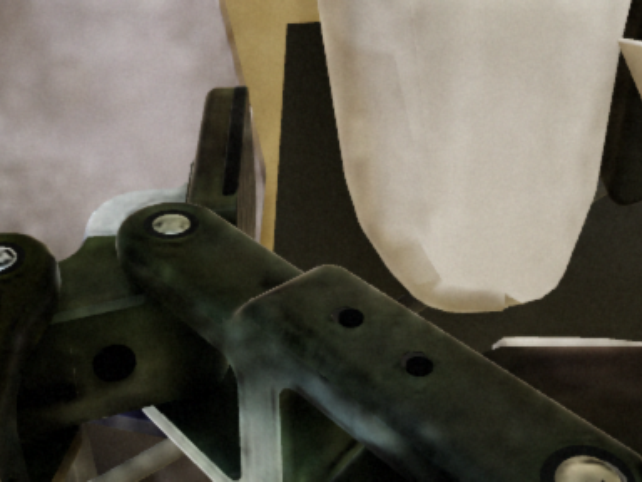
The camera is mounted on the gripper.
Looking at this photo, is pixel x=512, y=131 farther from the camera than pixel x=303, y=116? Write 1 for yes and 0 for no.
=> 0
How far does the camera sit from pixel x=30, y=256? (Unit: cm)
=> 10.8 centimeters.
Not the pixel distance, the real one: how far is pixel x=340, y=452 from pixel x=303, y=116? (Unit: cm)
=> 22.6 centimeters.
Looking at this photo, what's the depth of pixel x=340, y=452? (Unit: cm)
=> 10.5 centimeters.
How far away from the viewer does pixel x=550, y=51 sit? (Unit: cm)
=> 22.1 centimeters.
